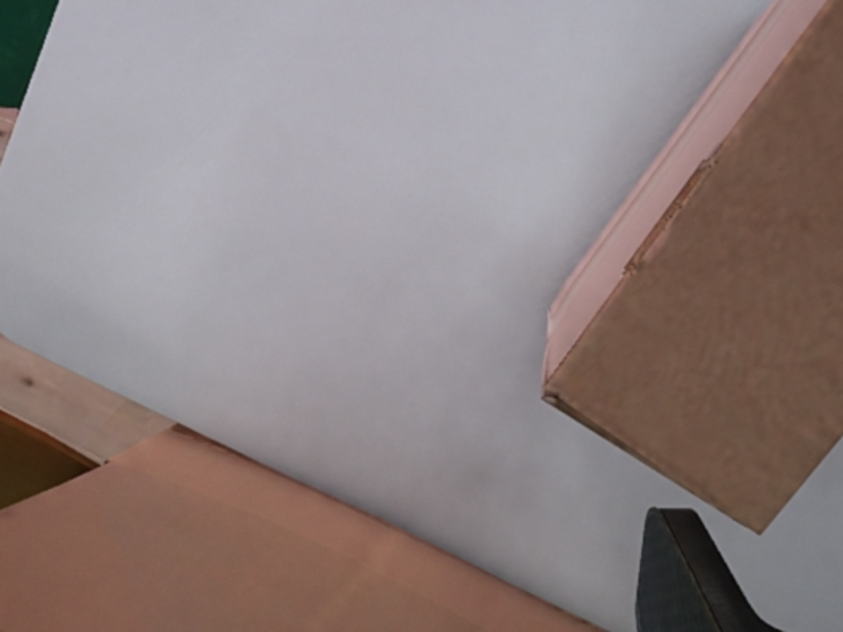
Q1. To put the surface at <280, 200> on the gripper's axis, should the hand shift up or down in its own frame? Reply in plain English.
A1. For pointing at the surface at <280, 200>, the required vertical shift in the gripper's own frame is down.

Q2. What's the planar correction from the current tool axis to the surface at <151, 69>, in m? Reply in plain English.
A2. The alignment correction needed for the surface at <151, 69> in the gripper's own frame is 0.134 metres left and 0.050 metres up.

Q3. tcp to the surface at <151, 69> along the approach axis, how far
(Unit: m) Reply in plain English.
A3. Along the tool axis, the surface at <151, 69> sits beyond the tool tip by 0.329 metres.

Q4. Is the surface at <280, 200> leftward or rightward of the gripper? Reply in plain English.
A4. The surface at <280, 200> lies to the gripper's left.

